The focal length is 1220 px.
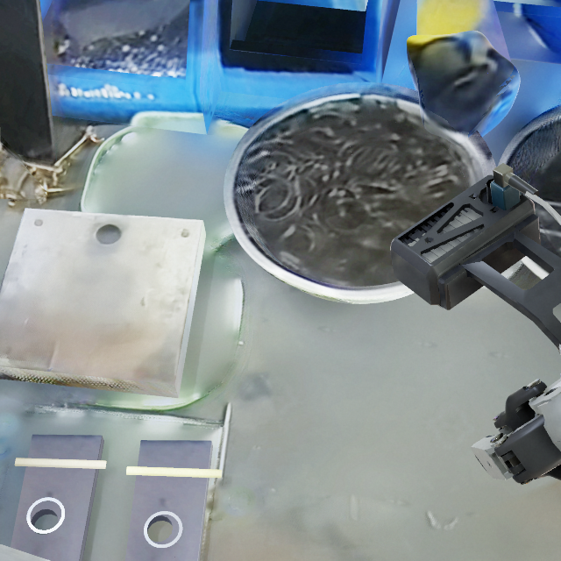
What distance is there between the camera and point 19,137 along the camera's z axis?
3.349ft

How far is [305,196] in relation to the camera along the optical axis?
932 mm

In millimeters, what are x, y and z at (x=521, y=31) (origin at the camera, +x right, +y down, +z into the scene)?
(204, -210, 1029)

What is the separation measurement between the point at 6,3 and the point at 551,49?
0.453 meters

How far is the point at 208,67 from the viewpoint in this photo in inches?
39.54

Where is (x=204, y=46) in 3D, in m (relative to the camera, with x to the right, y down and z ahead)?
(-0.061, -0.189, 0.984)

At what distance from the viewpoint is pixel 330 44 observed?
1.054 metres

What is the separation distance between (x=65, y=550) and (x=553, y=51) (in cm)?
57.6

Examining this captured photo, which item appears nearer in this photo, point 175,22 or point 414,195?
point 414,195

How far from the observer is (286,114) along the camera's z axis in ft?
3.145

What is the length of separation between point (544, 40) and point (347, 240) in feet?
0.902

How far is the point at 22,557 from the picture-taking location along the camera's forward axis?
0.283 m

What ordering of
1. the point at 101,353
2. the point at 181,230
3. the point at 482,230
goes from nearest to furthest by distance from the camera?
the point at 482,230 → the point at 101,353 → the point at 181,230

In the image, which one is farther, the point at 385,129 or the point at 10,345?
the point at 385,129

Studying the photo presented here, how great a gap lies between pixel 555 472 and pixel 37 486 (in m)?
0.396

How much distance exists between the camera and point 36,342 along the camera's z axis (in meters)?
0.902

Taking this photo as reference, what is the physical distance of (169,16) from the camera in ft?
3.562
